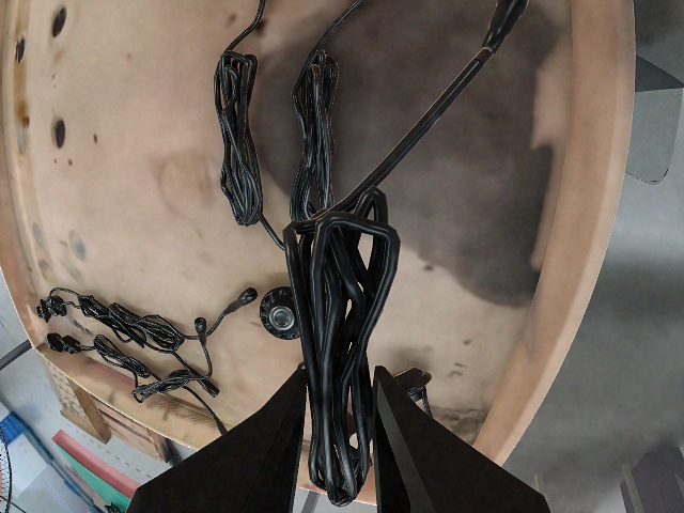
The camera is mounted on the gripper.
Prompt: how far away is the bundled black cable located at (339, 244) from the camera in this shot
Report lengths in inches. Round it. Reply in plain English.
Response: Along the camera's viewing axis, the bundled black cable located at (339, 244) is 3 in out.

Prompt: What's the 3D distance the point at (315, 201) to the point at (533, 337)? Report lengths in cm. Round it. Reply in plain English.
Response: Going straight from the point at (315, 201) to the point at (533, 337) covers 17 cm.

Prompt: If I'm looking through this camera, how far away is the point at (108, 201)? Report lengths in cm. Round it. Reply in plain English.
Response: The point at (108, 201) appears at a camera distance of 27 cm.

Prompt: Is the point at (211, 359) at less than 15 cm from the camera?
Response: no

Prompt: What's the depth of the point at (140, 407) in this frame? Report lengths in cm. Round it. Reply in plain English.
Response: The estimated depth of the point at (140, 407) from the camera is 35 cm.

